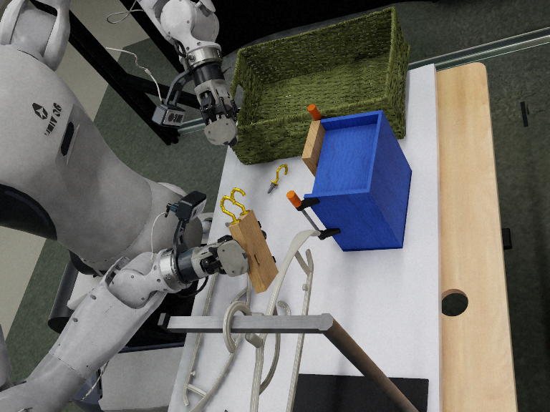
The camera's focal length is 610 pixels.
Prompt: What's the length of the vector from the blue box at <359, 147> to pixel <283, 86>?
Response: 0.49 m

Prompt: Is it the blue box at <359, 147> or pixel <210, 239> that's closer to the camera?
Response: The blue box at <359, 147>

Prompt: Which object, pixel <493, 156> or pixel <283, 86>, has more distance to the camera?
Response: Pixel <283, 86>

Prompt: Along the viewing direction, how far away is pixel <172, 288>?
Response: 1.09 m

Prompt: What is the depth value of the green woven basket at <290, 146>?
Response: 1.31 m

